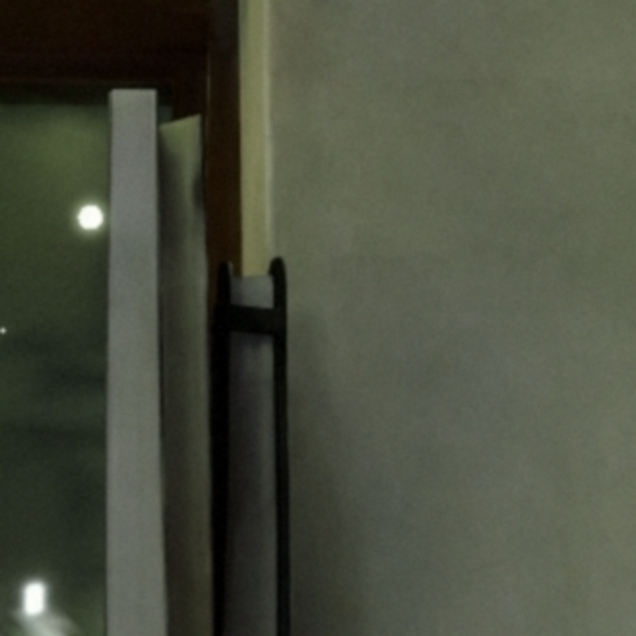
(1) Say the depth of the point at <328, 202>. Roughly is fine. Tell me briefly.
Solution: It's 30cm away.
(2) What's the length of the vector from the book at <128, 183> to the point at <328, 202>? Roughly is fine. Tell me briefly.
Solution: Roughly 13cm in a straight line.
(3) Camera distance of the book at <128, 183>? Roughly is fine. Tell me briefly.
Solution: I'd estimate 17cm.
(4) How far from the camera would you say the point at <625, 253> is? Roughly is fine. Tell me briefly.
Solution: 31cm or so.
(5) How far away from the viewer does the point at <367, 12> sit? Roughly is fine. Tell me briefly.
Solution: The depth is 32cm.
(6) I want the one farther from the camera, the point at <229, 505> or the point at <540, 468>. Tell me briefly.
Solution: The point at <540, 468>.
